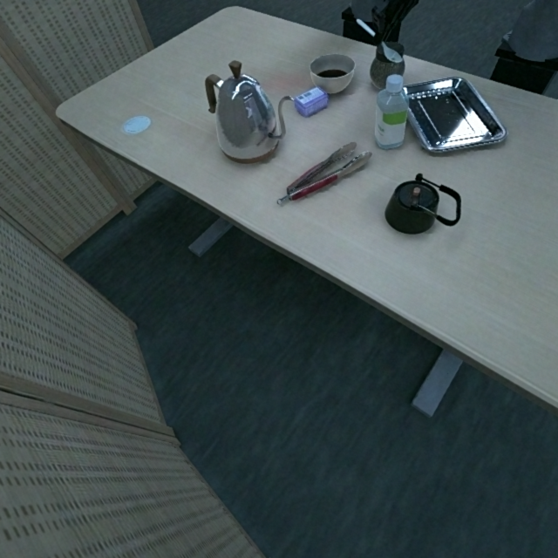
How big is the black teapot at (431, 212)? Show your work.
Physical span ≈ 12.3 cm
Opposite edges: (392, 193), (454, 224)
Span in pixels = √((454 − 392)² + (224 − 193)²) = 69 px
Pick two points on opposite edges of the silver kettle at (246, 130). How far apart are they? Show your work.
Physical span ≈ 15.7 cm
Opposite edges: (244, 163), (249, 88)
Span in pixels = √((249 − 244)² + (163 − 88)²) = 75 px
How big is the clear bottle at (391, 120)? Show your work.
Physical span ≈ 11.8 cm
Opposite edges: (389, 148), (393, 93)
Span in pixels = √((393 − 389)² + (148 − 93)²) = 55 px
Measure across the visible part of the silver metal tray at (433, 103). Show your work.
Physical span ≈ 19.4 cm
Opposite edges: (408, 120), (489, 107)
Span in pixels = √((489 − 408)² + (120 − 107)²) = 82 px
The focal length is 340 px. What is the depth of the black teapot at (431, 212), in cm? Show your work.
Depth = focal length × physical span / span in pixels = 340 × 12.3 / 69 = 60.6 cm
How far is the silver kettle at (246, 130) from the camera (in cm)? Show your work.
Depth = focal length × physical span / span in pixels = 340 × 15.7 / 75 = 71.2 cm
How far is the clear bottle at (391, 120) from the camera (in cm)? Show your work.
Depth = focal length × physical span / span in pixels = 340 × 11.8 / 55 = 72.9 cm
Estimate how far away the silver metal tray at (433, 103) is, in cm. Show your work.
Depth = focal length × physical span / span in pixels = 340 × 19.4 / 82 = 80.4 cm
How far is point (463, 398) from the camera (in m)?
1.140
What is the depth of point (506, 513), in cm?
97.3
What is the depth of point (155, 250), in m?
1.598
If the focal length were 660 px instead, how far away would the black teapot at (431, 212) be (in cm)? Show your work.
Depth = focal length × physical span / span in pixels = 660 × 12.3 / 69 = 117.7 cm
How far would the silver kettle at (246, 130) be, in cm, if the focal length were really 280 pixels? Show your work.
Depth = focal length × physical span / span in pixels = 280 × 15.7 / 75 = 58.6 cm
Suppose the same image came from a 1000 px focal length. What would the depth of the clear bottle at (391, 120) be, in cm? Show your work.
Depth = focal length × physical span / span in pixels = 1000 × 11.8 / 55 = 214.5 cm
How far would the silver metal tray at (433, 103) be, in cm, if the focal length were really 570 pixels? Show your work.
Depth = focal length × physical span / span in pixels = 570 × 19.4 / 82 = 134.9 cm
